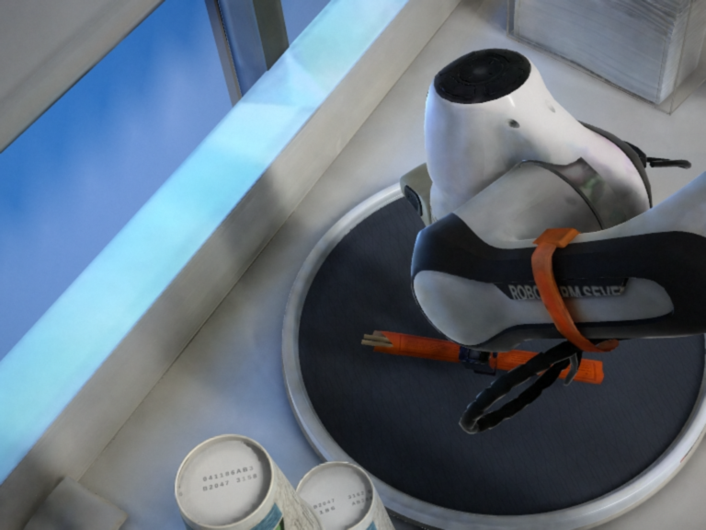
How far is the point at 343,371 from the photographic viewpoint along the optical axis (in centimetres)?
100.7

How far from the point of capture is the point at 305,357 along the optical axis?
3.352 ft

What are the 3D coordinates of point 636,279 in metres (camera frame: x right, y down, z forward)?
(0.147, 0.007, 0.505)

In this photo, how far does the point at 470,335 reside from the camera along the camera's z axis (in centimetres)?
63.6

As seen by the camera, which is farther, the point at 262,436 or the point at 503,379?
the point at 262,436

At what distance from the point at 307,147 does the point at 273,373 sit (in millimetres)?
280

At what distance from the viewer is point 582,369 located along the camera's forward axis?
0.922m

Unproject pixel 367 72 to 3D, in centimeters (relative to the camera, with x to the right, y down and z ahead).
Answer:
(1.8, -24.1, 121.6)

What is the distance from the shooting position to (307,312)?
3.469 feet

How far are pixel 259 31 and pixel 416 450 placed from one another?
0.523m

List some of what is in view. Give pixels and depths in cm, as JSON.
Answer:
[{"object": "red wrapped chopsticks", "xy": [433, 351], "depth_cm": 95.4}, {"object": "clear towel holder", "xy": [675, 67], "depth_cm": 116.1}]

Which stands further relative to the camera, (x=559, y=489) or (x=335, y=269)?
(x=335, y=269)

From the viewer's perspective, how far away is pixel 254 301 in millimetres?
1100

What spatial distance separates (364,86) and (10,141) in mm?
505

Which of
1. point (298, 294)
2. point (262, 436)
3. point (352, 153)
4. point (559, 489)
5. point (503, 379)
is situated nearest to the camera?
point (503, 379)

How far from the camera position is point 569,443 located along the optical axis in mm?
930

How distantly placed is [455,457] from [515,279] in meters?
0.401

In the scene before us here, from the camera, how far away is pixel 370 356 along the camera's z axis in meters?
1.015
